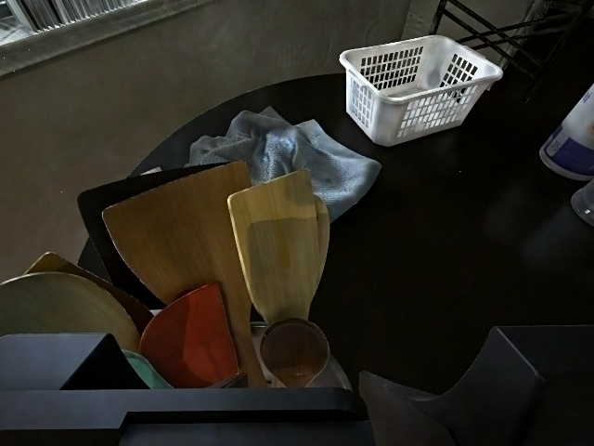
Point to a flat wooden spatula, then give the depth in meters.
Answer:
(275, 287), 0.191 meters

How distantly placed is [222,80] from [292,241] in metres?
1.005

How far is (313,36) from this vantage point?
130.9cm

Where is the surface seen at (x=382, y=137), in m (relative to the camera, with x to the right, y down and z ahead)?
(0.169, -0.167, 0.618)

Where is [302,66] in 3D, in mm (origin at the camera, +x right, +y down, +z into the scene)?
(22, -675, 1354)

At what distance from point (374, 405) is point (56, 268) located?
6.44 inches

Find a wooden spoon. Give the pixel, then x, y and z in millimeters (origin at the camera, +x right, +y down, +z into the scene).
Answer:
[307, 347], at (7, 84, 211)

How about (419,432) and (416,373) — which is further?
(416,373)

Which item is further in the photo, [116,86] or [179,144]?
[116,86]

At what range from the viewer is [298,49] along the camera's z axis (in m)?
1.275

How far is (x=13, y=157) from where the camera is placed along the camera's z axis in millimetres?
682

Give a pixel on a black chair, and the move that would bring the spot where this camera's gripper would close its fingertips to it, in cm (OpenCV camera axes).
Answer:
(569, 35), offset (88.1, -68.2, 86.7)

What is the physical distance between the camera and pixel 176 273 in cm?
19.1

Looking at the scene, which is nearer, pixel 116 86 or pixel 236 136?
pixel 236 136

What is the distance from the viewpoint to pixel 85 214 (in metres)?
0.153

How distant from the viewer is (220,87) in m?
1.048

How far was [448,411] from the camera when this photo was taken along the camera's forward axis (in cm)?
6.6

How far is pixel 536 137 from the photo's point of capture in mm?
671

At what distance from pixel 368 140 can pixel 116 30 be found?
0.614 metres

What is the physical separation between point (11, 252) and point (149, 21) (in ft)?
2.167

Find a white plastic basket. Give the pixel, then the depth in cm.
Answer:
[399, 108], 56.0 cm
